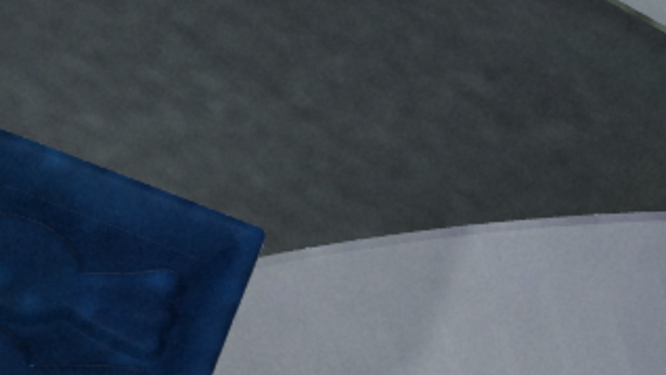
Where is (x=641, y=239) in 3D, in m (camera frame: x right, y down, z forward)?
(0.062, 0.011, 0.587)

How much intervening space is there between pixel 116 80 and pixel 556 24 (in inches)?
9.40

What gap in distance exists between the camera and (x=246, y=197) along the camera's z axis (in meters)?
1.438

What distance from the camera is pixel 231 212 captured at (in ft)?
4.698

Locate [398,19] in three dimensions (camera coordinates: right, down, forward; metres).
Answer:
(0.034, -0.087, 1.511)

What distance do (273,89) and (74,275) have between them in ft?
3.421

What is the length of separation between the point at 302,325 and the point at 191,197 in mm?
874

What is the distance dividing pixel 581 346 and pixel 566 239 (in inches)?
0.95

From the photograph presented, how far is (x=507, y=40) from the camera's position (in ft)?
4.982

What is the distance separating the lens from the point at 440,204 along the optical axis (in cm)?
145.9

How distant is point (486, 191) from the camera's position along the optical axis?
57.82 inches

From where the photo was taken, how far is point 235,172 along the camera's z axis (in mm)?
1444

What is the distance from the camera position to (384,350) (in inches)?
22.10

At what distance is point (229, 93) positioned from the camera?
57.76 inches

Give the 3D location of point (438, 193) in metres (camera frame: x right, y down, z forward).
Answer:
(0.053, 0.003, 1.462)

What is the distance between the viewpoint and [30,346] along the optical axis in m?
0.427
